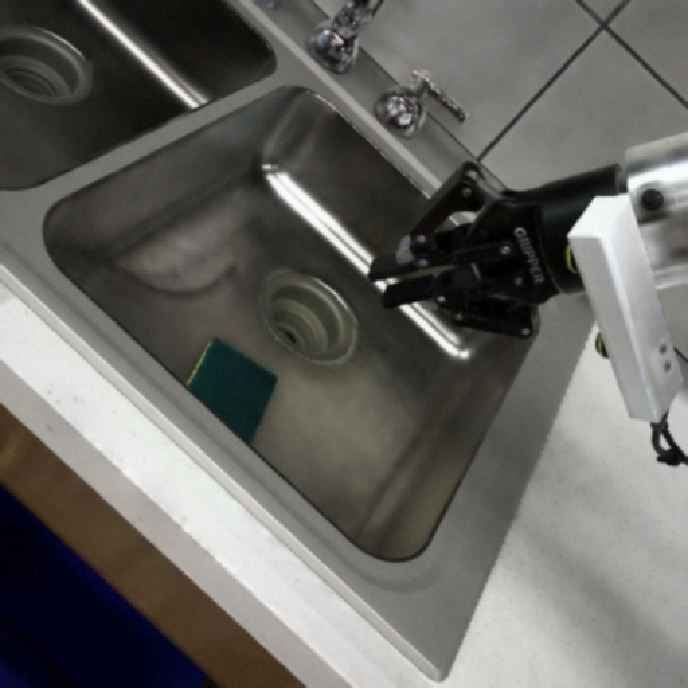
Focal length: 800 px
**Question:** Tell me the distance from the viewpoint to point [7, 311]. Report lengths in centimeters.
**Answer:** 49.4

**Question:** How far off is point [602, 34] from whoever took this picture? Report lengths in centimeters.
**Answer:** 82.5

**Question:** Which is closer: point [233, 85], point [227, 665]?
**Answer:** point [227, 665]

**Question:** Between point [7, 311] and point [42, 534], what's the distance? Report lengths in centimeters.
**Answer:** 62.9

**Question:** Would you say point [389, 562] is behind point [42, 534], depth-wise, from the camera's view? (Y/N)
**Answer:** N

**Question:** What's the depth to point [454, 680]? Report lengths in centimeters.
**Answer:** 52.4

